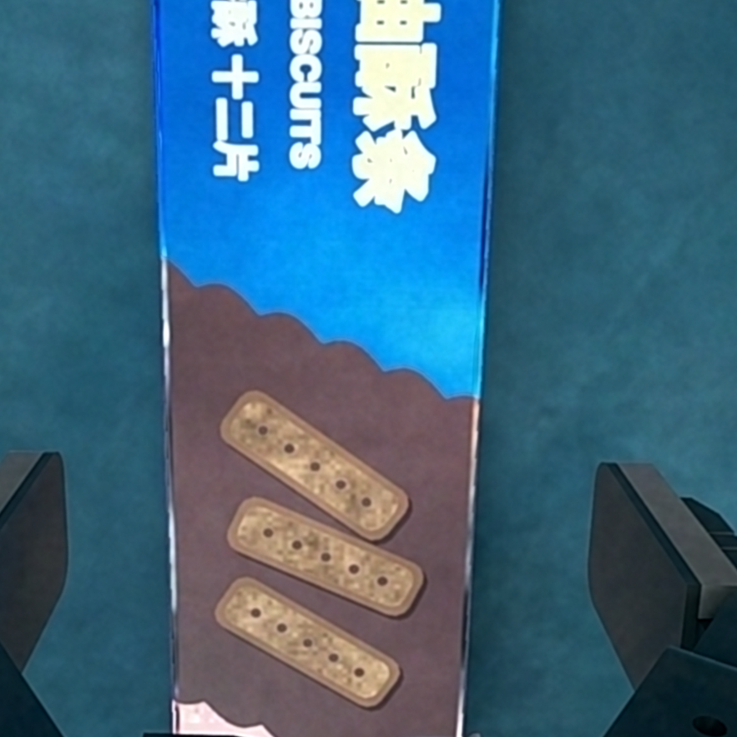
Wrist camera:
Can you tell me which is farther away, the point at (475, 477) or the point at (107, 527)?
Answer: point at (107, 527)
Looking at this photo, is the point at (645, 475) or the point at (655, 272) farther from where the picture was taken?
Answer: point at (655, 272)
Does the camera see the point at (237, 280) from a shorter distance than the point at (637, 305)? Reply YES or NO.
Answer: YES.
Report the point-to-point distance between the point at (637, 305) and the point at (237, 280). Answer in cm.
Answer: 9.4
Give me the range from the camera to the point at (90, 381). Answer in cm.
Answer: 21.8
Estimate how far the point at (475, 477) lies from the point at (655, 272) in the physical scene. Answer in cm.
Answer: 6.9
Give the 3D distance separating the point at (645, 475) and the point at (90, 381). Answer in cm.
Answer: 12.5
